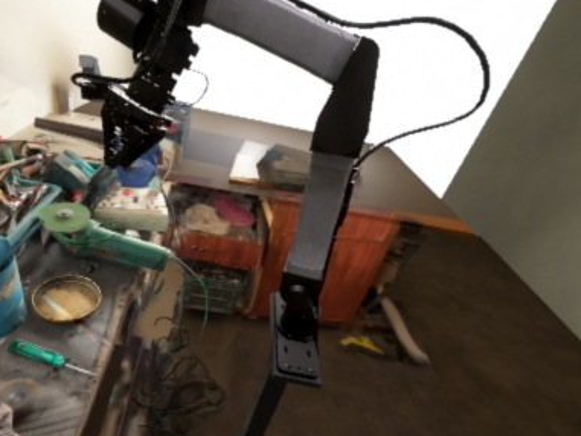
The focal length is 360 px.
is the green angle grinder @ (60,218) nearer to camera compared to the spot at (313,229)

No.

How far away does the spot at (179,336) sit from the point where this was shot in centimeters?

169.1

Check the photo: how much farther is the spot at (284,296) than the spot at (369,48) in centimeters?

16.9

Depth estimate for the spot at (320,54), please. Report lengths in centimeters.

45.5

